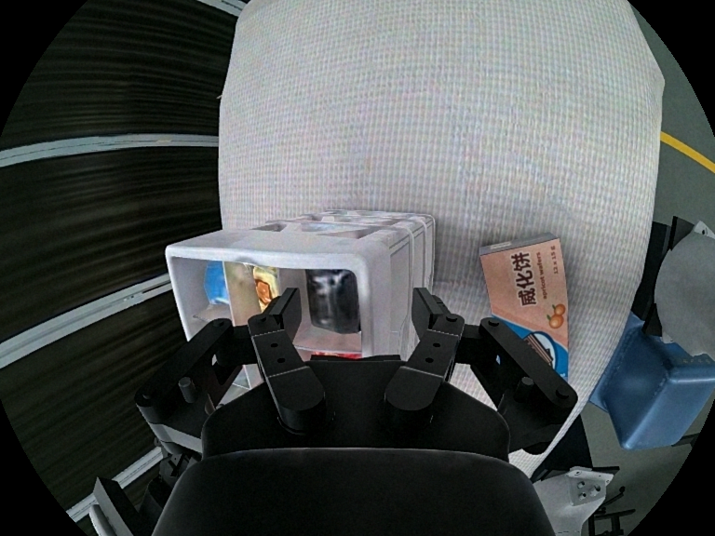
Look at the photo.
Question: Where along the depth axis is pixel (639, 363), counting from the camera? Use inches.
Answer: 10.5

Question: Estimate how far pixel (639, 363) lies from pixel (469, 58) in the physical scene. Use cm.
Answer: 60.0

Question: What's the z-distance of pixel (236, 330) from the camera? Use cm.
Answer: 10.6

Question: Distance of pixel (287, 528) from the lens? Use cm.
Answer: 1.5

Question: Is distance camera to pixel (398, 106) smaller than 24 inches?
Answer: Yes

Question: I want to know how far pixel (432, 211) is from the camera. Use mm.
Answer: 312

